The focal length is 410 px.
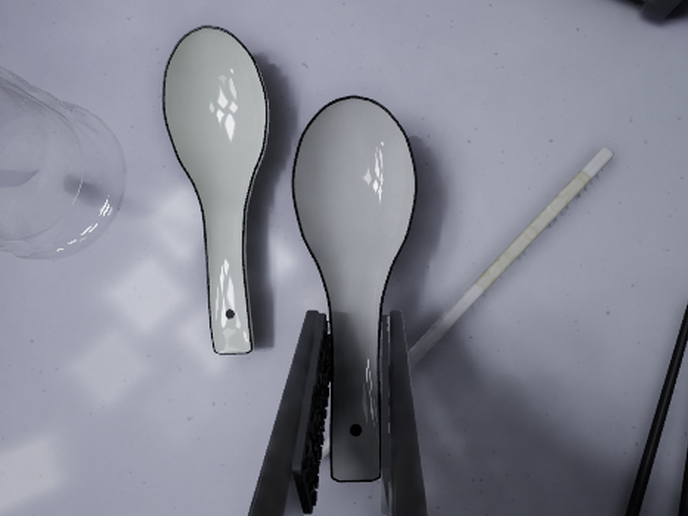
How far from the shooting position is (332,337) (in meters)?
0.137

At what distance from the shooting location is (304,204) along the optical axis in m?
0.148

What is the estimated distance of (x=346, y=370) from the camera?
0.450 ft

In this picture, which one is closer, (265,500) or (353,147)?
(265,500)

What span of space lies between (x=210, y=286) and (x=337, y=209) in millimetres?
61

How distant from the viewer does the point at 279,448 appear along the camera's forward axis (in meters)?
0.096

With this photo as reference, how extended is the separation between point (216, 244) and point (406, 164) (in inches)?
3.28

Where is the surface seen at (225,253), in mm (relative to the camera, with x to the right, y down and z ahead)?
(-48, -2, 171)

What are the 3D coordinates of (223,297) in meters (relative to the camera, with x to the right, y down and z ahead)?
(-0.048, 0.016, 0.170)

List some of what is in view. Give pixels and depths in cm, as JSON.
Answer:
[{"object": "white chopstick", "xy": [439, 333], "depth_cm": 16.4}, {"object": "white ceramic spoon", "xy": [360, 200], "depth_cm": 15.5}]

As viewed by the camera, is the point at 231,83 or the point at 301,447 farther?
the point at 231,83

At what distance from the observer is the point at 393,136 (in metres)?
0.146

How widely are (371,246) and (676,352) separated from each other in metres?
0.130

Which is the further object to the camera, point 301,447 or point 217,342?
point 217,342

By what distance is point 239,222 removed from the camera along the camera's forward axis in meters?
0.172

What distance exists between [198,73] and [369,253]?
105 millimetres

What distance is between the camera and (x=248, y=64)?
0.168m

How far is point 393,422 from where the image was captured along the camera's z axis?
0.099 m
